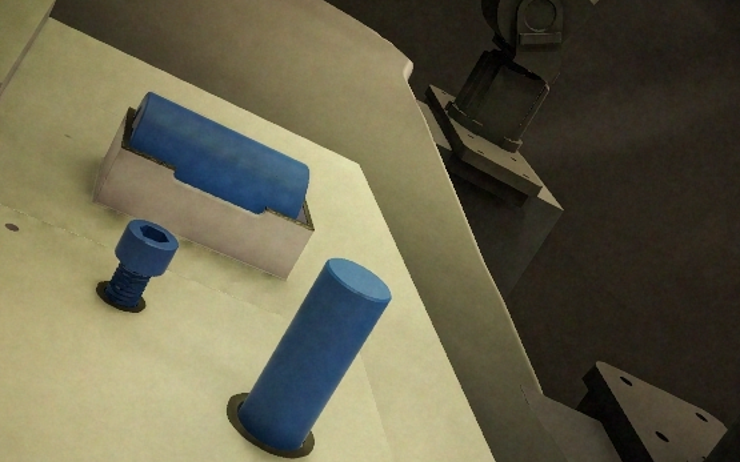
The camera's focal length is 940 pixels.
Q1. dist the small blue fastener @ (144, 257) to the large blue cylinder @ (256, 169)? I need it in inches. Number only.
A1. 3.5

Q2. The small blue fastener @ (144, 257) is how far from the camera? I need it in inches. Number only.
A2. 8.6

Q3. Estimate how far from the lens the large blue cylinder @ (256, 169) is. I need it in inches. Number only.
A3. 11.9

Q4. The surface at (330, 417) is how far from the camera? I need it in inches. Number only.
A4. 9.0

Q5. Could you estimate how far the surface at (24, 109) is from the camera? I need it in inches. Number only.
A5. 12.8

Q6. I'd like the distance from the camera to the surface at (527, 436). I need it in inches. Number only.
A6. 12.7

Q7. What's the straight distance from the surface at (102, 457) over to the surface at (330, 417)? I need it in inches. Number only.
A7. 2.7

